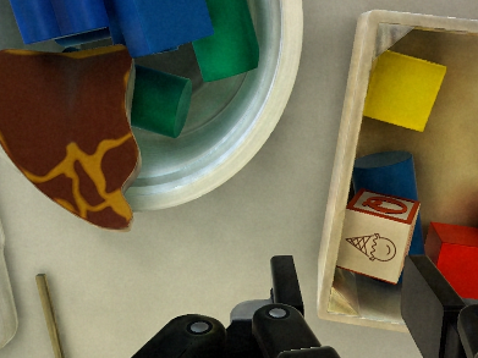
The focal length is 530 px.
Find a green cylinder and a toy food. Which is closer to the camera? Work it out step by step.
Green cylinder: at (168, 115), depth ≈ 24.2 cm
Toy food: at (58, 149), depth ≈ 21.9 cm
Compare the depths: 21.9 < 24.2
Closer: toy food
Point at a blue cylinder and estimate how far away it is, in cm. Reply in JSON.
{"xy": [386, 169], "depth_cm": 24.0}
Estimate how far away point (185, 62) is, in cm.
26.2
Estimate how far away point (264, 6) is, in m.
0.224
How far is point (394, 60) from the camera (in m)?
0.225
